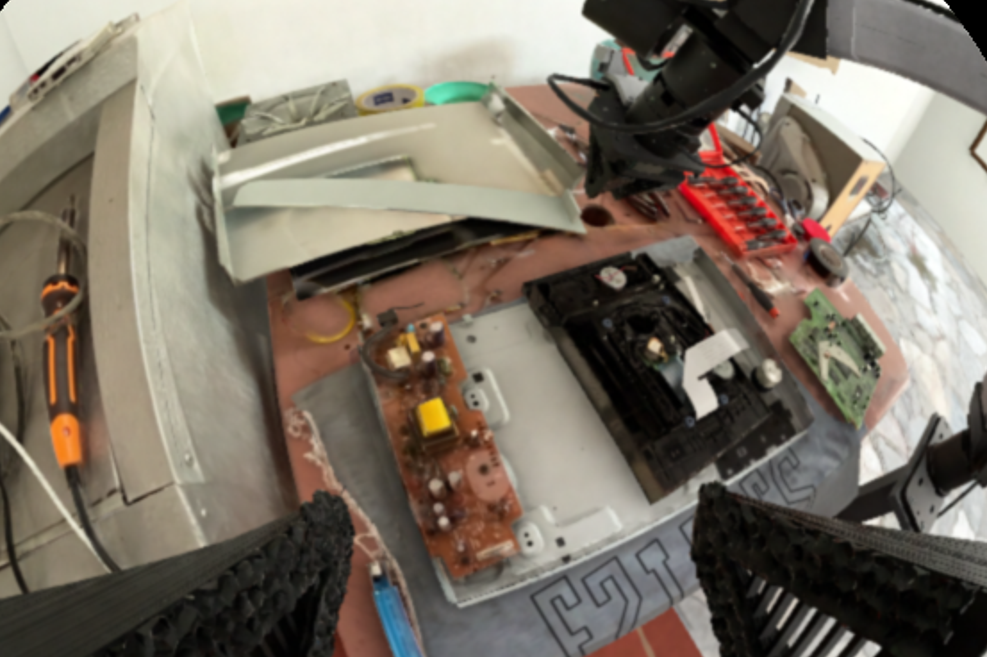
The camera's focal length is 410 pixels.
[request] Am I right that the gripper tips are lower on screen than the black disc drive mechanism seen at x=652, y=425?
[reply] yes
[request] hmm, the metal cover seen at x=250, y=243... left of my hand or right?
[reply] left
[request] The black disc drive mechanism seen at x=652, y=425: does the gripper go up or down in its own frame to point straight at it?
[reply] down
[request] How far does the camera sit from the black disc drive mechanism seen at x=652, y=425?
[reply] 294 mm
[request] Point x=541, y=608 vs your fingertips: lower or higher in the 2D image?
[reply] lower
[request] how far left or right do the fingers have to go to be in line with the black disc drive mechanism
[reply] right by 123 mm
